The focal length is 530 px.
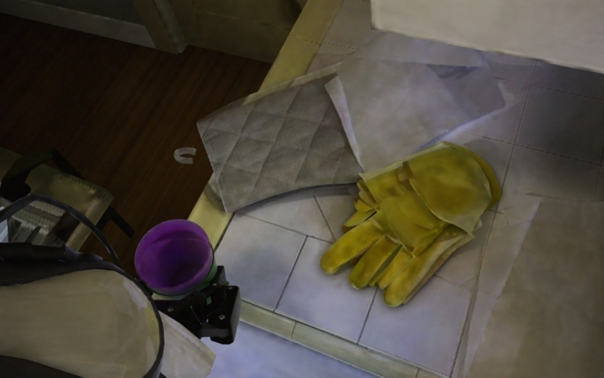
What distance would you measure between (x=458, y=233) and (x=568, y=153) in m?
0.211

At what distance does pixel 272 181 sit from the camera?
712 millimetres

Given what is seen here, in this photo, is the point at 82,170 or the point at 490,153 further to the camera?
the point at 82,170

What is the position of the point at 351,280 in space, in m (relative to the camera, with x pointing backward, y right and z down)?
(-0.641, 0.060, 0.111)

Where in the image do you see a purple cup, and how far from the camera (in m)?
(163, 268), 0.580 m

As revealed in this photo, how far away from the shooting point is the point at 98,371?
9.64 inches

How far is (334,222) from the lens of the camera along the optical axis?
27.57 inches

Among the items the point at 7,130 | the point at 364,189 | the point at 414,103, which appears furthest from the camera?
the point at 7,130

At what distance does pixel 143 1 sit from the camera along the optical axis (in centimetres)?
198.3

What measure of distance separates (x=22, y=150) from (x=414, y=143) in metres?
1.825

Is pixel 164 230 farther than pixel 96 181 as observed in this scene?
No

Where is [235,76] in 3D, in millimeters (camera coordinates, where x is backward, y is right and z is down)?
(-2095, -264, -447)

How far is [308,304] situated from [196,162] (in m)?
1.344

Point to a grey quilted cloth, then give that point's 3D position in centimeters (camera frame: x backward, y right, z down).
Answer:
(315,141), at (-73.6, 1.9, -6.6)

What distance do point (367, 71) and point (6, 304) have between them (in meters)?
0.643

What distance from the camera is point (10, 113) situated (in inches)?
85.18

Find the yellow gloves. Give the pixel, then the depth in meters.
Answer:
(462, 187), 0.652 meters

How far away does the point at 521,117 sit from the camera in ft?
2.434

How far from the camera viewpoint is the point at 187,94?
82.02 inches

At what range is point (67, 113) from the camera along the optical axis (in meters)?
2.122
